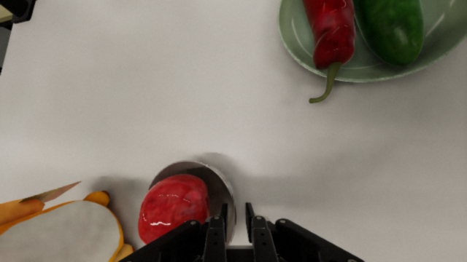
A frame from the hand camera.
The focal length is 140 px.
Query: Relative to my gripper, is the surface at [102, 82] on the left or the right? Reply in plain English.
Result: Looks like left.
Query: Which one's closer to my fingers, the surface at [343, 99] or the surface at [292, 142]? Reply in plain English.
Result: The surface at [292, 142] is nearer.
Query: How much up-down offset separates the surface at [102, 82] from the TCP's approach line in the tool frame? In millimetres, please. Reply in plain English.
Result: Looks like 206 millimeters up.
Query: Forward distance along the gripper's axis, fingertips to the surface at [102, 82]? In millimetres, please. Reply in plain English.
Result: Something like 109 millimeters.
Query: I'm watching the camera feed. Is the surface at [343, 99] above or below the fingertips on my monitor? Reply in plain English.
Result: The surface at [343, 99] appears above the fingertips in the picture.
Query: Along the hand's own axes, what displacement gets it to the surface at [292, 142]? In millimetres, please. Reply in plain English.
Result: Go 77 millimeters right, 80 millimeters up and 21 millimeters forward.
